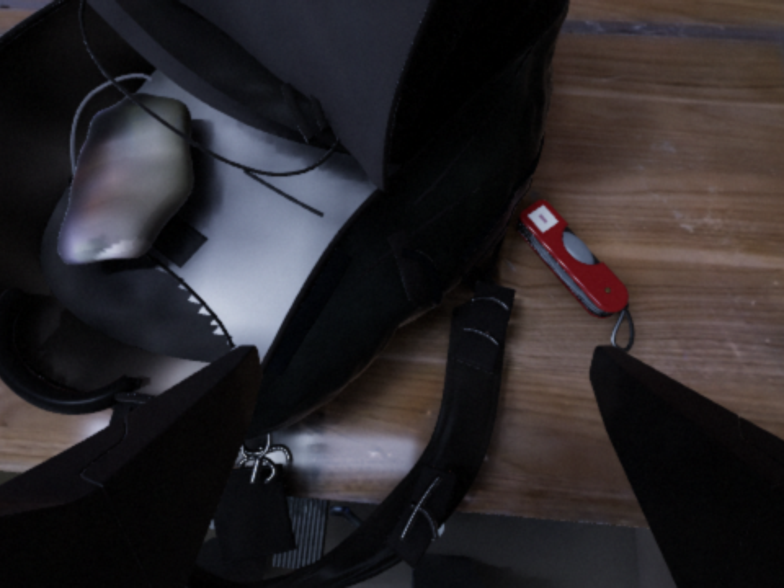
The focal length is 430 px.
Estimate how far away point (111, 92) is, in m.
0.39
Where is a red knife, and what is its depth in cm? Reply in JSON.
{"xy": [593, 294], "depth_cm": 35.0}
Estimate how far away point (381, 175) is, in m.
0.27
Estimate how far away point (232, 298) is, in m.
0.33
